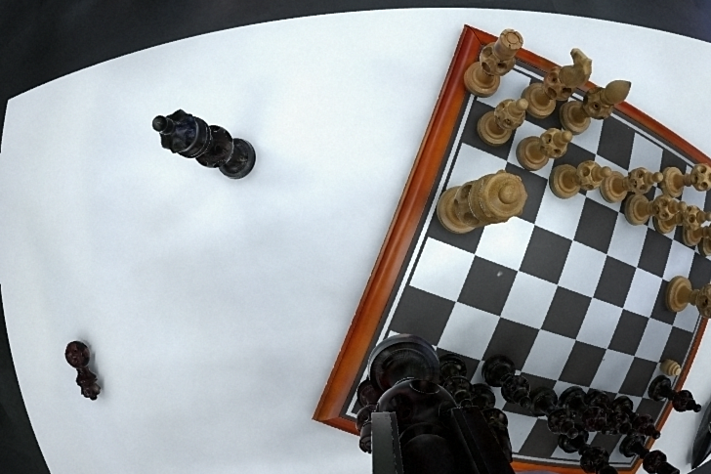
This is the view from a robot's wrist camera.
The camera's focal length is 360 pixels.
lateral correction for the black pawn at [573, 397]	right
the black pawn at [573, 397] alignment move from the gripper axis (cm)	right by 15.7 / down by 9.3
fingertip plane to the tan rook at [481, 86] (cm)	17.3
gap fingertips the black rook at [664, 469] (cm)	31.9
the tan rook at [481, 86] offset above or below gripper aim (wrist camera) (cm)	up by 16.7
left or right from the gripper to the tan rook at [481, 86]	right
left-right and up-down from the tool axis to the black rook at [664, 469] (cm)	right by 24.5 / down by 17.0
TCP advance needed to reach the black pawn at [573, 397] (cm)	17.0
